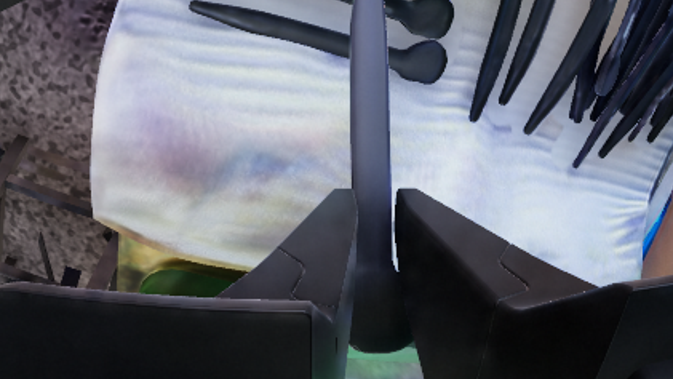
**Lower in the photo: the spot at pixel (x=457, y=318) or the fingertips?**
the spot at pixel (x=457, y=318)

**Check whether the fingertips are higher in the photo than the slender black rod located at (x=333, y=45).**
no

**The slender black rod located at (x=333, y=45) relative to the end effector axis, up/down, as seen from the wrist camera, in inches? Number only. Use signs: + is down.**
-0.7

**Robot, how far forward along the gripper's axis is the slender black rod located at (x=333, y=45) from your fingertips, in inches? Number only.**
3.6

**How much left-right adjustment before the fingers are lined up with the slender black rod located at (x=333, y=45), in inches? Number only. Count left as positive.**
+0.2

